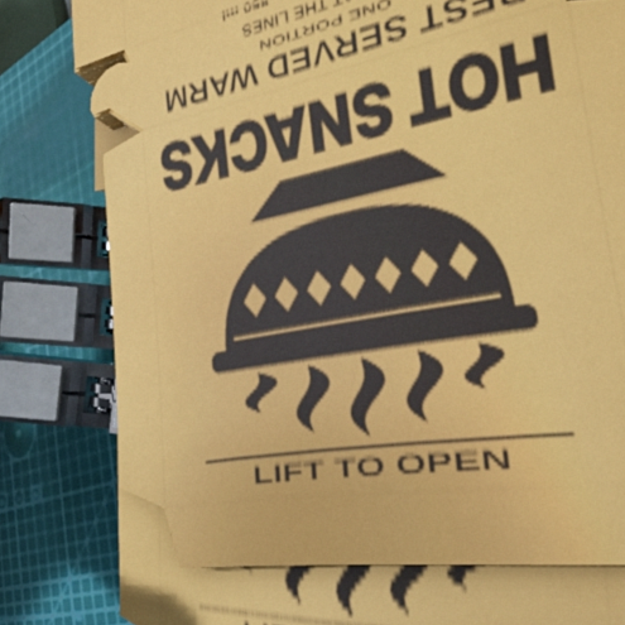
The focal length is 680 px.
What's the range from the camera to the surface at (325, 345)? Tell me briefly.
It's about 23.3 cm away.
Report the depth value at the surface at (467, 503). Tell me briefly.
Estimated at 20.6 cm.
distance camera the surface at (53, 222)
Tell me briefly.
Roughly 33.0 cm.
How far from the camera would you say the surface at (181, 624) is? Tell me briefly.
Around 26.0 cm.
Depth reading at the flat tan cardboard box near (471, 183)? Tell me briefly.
Maybe 21.8 cm.
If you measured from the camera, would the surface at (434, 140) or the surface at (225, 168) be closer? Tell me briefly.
The surface at (434, 140), by the look of it.
